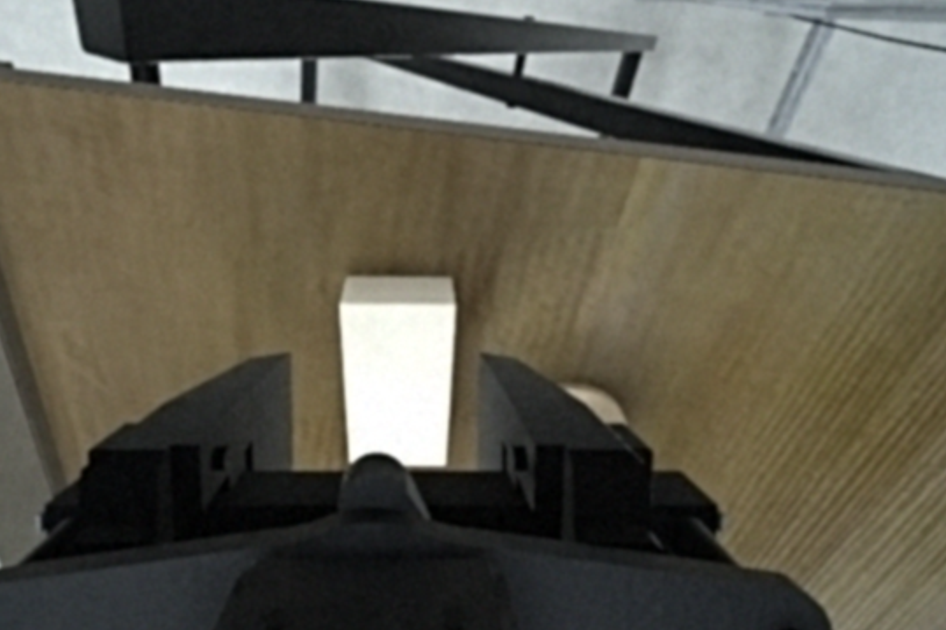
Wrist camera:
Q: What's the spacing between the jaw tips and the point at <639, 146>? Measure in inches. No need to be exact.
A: Roughly 4 inches.
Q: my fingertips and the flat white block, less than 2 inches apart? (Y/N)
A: Y.
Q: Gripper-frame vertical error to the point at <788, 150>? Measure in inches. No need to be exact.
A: 3 inches up.
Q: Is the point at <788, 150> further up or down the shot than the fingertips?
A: Up.
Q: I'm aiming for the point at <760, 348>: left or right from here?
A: Right.
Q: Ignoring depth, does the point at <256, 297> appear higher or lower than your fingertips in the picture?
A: Higher.
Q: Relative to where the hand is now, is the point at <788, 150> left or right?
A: Right.
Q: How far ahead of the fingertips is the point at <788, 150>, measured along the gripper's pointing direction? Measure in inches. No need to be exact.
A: Roughly 5 inches.
